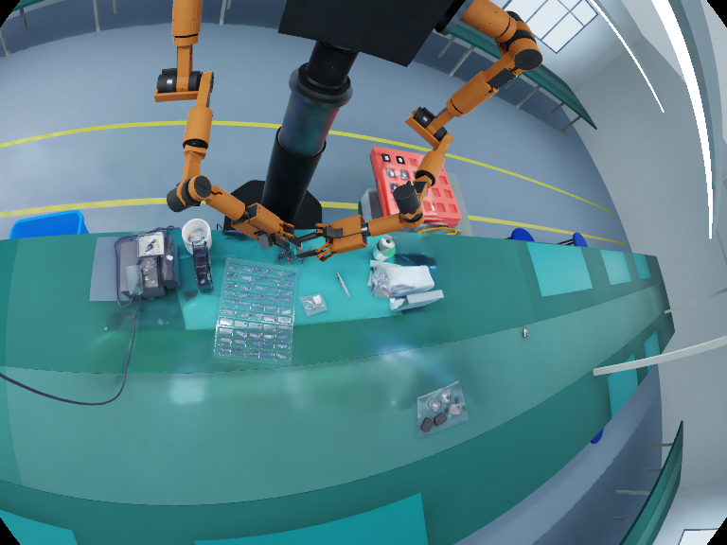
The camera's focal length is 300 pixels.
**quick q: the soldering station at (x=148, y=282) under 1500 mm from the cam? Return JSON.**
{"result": true}

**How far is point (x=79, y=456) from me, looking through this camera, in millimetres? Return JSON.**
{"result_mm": 475}

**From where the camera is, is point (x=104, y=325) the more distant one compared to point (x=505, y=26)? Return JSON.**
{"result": true}

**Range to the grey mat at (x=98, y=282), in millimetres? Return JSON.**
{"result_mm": 670}

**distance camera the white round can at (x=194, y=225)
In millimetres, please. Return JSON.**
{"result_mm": 807}

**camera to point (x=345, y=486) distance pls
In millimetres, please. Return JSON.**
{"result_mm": 771}

